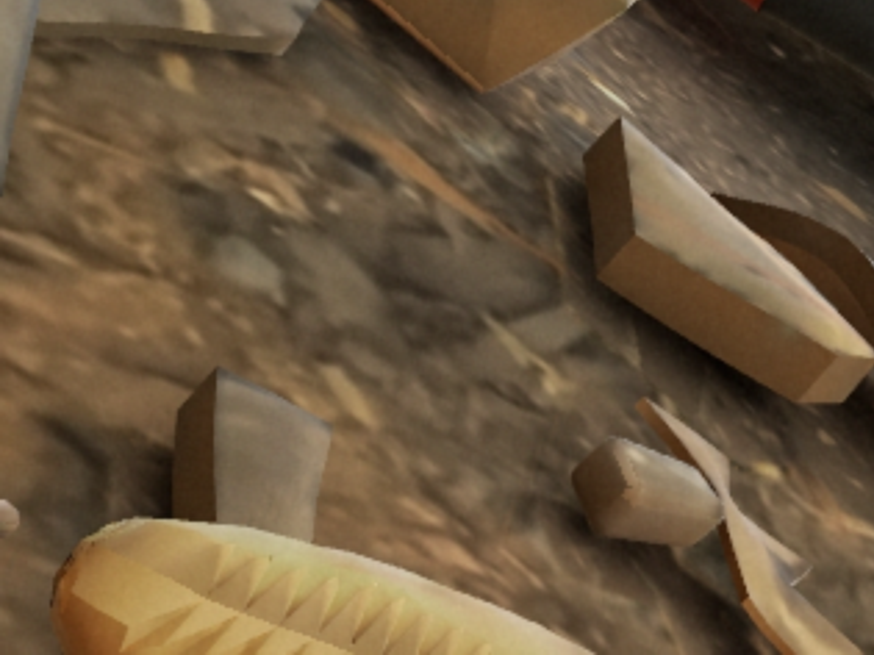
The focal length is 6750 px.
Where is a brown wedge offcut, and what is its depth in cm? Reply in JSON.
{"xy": [772, 312], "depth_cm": 106.6}
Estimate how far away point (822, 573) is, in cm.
104.6
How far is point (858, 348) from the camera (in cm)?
107.5
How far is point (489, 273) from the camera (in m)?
1.044
